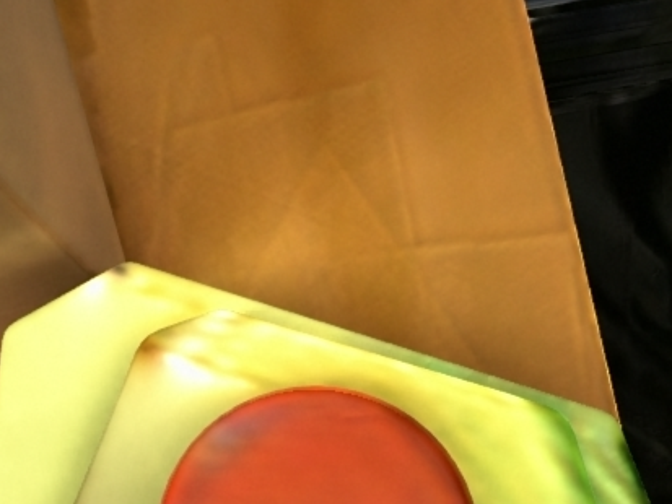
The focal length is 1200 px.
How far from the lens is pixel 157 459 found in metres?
0.179

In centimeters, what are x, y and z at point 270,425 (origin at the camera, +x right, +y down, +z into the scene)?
(-0.8, 2.2, 15.4)

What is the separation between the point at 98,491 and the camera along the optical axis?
178mm

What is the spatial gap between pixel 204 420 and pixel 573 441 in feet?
0.181

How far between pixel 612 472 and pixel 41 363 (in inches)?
3.73

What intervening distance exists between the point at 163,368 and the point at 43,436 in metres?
0.029

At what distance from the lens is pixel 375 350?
198 millimetres

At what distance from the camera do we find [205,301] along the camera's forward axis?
20.1 cm

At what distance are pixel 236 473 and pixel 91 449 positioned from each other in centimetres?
5.1

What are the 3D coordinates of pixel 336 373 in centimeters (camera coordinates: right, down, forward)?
(0.0, 1.8, 18.1)

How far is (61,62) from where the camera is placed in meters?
0.262

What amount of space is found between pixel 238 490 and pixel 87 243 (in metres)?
0.086

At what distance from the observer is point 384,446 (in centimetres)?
15.3

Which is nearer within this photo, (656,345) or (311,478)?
(311,478)

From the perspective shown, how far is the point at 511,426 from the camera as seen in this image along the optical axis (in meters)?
0.178

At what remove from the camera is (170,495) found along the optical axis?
0.500 ft

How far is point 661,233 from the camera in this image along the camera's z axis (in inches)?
45.83

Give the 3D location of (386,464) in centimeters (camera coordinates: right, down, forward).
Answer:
(0.6, 2.7, 15.3)

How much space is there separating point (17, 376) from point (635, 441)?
97.6cm
